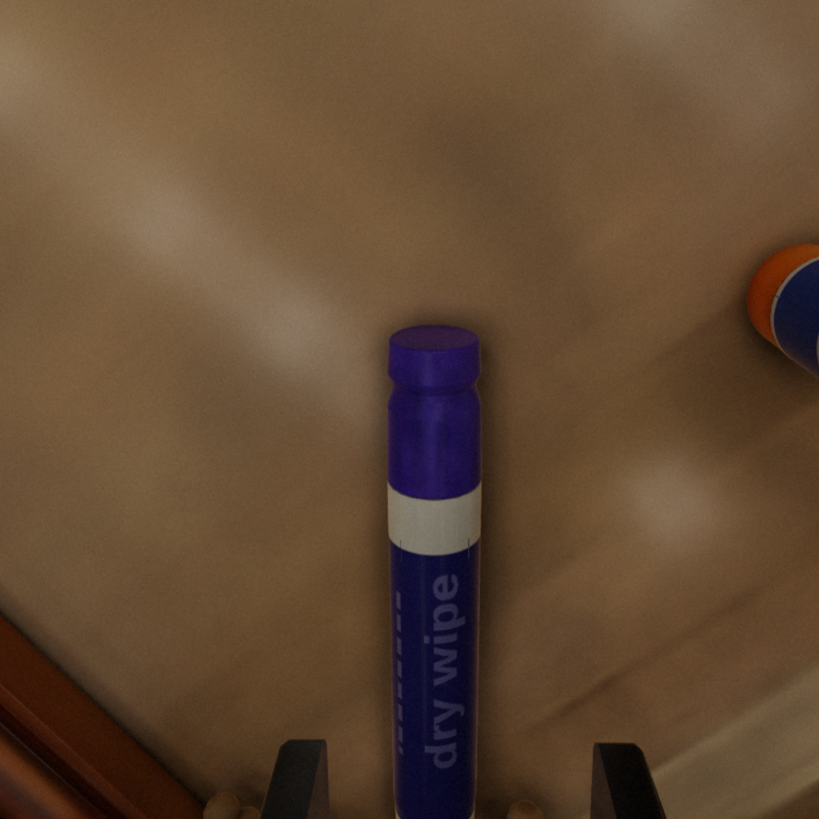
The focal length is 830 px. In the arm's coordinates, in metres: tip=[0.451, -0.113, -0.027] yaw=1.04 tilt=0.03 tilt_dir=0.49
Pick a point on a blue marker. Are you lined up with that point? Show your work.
Blue marker: pixel (439, 527)
Spot straight below the gripper: (453, 656)
Offset right in the picture ≈ -0.003 m
Offset up in the picture ≈ 0.027 m
Picture right, in the arm's axes = (cos(yaw), sin(yaw)) = (cos(1.04), sin(1.04)) = (0.506, 0.862)
Picture up, in the arm's axes = (-sin(yaw), cos(yaw)) = (-0.862, 0.506)
Move = offset right × picture right + offset up × picture up = -0.003 × (0.506, 0.862) + 0.027 × (-0.862, 0.506) = (-0.025, 0.011) m
Goal = tip + move = (0.451, -0.113) + (-0.025, 0.011) = (0.426, -0.102) m
Distance to move = √((-0.025)² + 0.011²) = 0.027 m
Lined up (within 0.02 m)? 0.027 ≥ 0.02, so no
